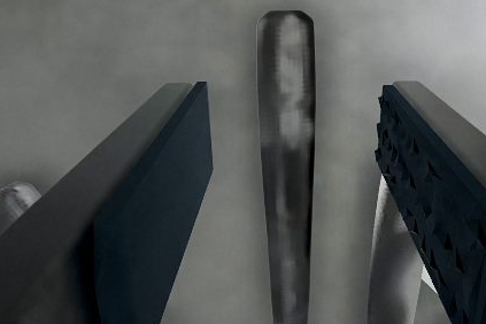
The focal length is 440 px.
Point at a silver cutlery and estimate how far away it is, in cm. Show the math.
Pixel: (276, 38)
Endpoints: (264, 202), (313, 202)
Apparent span = 313 - 264 = 49 px
Physical span ≈ 1.4 cm
Distance = focal length · physical span / apparent span = 440 · 1.4 / 49 = 12.6 cm
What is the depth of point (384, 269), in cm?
13.5
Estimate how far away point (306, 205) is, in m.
0.129
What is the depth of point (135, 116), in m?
0.070
